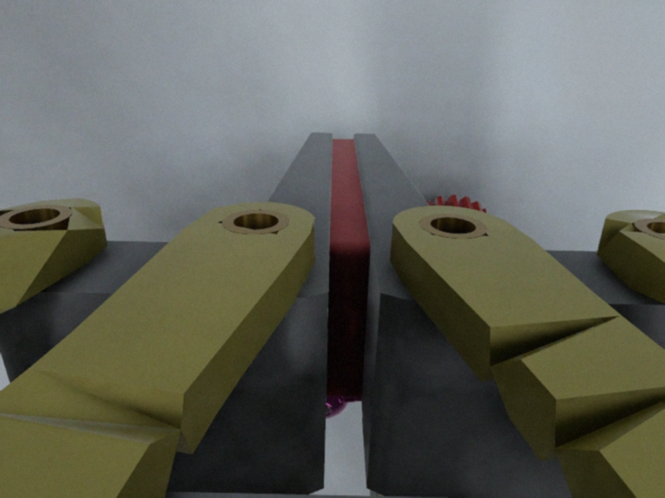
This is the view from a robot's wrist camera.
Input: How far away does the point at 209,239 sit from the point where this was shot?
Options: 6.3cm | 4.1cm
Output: 4.1cm
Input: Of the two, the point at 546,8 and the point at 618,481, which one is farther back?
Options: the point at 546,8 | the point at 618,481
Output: the point at 546,8
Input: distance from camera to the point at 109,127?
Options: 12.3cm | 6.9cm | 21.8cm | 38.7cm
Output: 12.3cm
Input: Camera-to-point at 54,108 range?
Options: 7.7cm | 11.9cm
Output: 11.9cm
